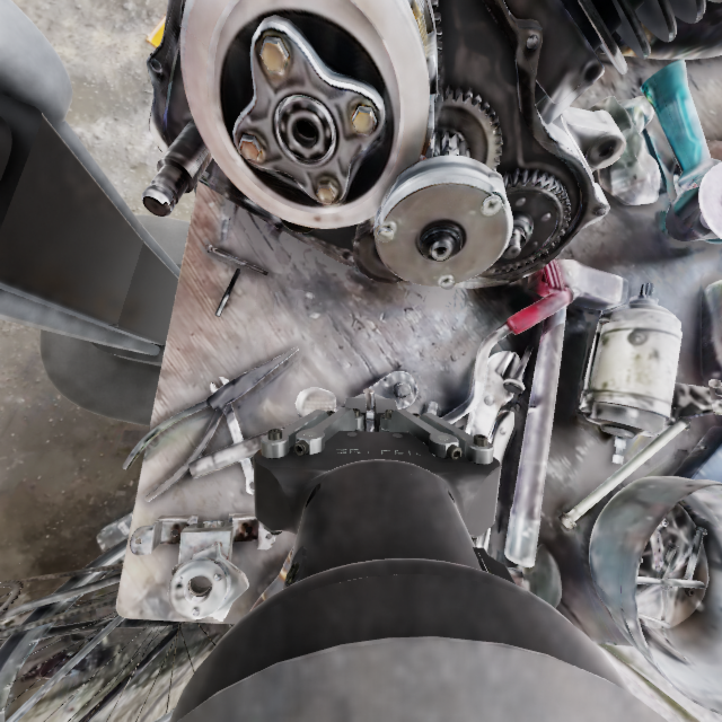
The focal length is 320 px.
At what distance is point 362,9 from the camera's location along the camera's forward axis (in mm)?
118

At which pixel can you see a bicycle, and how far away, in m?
[45, 609], 0.705 m

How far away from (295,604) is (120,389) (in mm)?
944

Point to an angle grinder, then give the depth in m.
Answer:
(689, 147), 0.346 m

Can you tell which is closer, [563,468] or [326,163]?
[326,163]

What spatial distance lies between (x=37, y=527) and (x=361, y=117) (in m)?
1.406

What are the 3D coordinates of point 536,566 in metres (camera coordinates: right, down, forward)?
(0.180, 0.211, 0.333)

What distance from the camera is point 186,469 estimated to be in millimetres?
310

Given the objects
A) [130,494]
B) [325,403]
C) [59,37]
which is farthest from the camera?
[59,37]

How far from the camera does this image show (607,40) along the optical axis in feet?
0.522

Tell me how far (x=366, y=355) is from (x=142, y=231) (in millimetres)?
471

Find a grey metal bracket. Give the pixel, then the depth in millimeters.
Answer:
[151,535], 281 millimeters

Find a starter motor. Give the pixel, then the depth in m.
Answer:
(624, 350), 0.325 m

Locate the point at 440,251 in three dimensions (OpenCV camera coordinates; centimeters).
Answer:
(4.3, -5.9, 17.5)

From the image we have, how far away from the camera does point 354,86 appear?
0.439ft

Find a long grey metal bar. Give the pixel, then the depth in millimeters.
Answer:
[525, 489], 326 millimeters

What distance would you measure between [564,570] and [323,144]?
0.447 metres

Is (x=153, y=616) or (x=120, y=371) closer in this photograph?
(x=153, y=616)

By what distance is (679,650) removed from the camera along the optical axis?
324 millimetres

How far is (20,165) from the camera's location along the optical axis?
27.8cm

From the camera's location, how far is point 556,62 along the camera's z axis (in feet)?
0.585

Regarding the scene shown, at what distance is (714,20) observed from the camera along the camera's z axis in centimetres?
36.4
